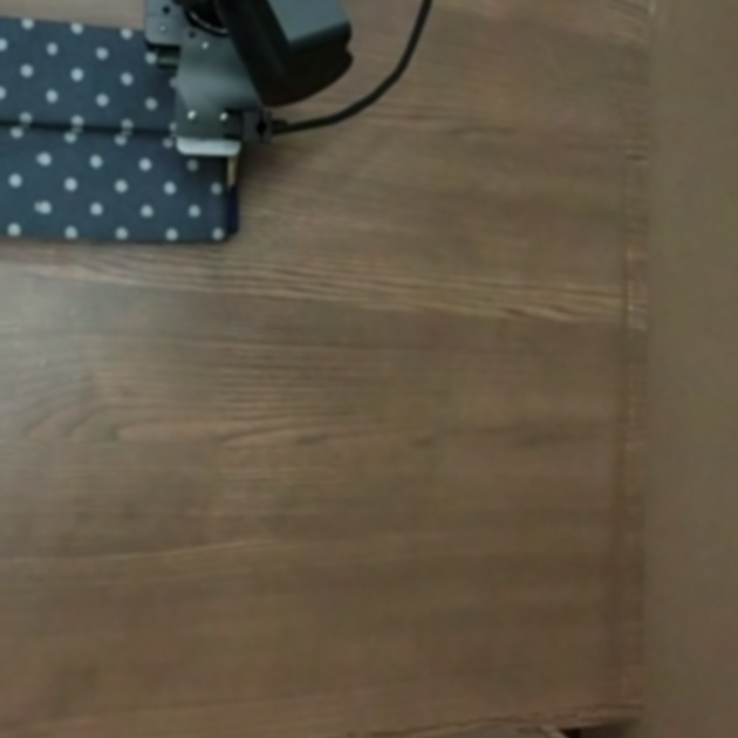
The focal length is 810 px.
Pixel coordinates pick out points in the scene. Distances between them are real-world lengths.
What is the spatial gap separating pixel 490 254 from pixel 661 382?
20.7 centimetres

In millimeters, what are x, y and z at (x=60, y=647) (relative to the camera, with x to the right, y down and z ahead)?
(-231, 206, 625)

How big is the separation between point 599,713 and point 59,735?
474 millimetres

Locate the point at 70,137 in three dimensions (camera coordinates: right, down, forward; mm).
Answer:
(-222, -172, 588)

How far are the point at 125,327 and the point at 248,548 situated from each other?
0.20 metres

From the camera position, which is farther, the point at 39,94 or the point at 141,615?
the point at 141,615

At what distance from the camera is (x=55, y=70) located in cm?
58.3

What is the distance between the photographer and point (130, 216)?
23.85 inches

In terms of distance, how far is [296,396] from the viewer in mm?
681

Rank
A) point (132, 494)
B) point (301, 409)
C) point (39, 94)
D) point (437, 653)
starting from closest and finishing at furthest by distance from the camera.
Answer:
point (39, 94) → point (132, 494) → point (301, 409) → point (437, 653)

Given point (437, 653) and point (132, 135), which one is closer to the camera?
point (132, 135)

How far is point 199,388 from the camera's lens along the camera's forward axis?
0.65 metres

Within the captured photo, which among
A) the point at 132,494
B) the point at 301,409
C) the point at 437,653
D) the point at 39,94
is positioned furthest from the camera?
the point at 437,653

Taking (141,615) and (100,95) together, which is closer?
(100,95)

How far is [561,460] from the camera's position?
0.77 m

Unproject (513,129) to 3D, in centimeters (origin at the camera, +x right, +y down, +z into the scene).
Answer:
(13.5, -22.4, 74.5)

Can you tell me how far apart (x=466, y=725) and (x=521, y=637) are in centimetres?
8.8

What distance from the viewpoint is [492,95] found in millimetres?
736

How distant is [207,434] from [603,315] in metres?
0.39

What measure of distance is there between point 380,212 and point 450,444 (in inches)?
8.43

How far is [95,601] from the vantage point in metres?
0.63

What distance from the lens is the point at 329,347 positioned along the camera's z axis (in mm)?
690

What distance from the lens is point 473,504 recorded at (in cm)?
74.0
